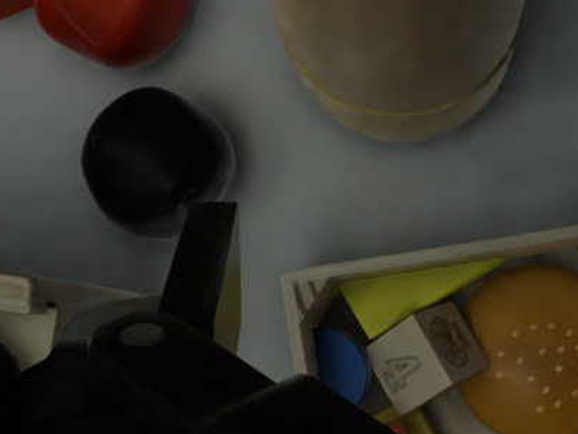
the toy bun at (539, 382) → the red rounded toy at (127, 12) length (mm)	213
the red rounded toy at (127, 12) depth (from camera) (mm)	399
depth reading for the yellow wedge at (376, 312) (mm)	379
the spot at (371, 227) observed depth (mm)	417
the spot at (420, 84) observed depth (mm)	331
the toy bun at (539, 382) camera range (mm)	378
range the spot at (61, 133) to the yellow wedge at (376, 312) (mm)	158
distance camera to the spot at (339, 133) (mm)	423
